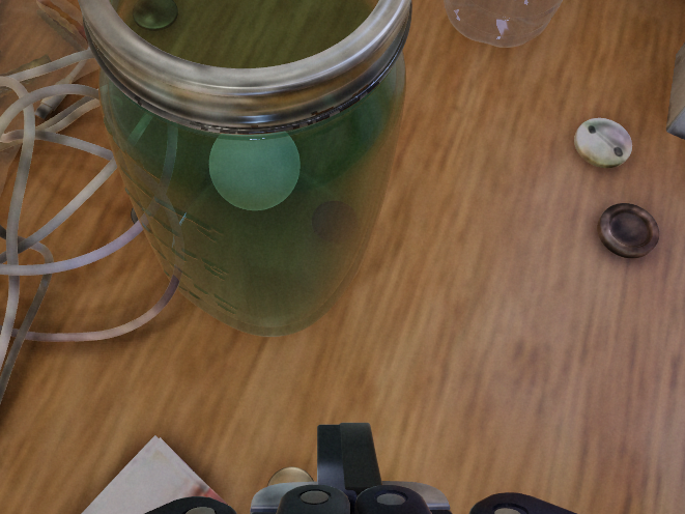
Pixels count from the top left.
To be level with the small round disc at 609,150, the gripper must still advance 20 centimetres.
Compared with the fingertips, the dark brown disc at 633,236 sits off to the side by 14 centimetres right.
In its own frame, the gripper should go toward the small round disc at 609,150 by 14 centimetres right and 8 centimetres up.
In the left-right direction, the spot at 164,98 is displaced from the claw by 4 centimetres left.
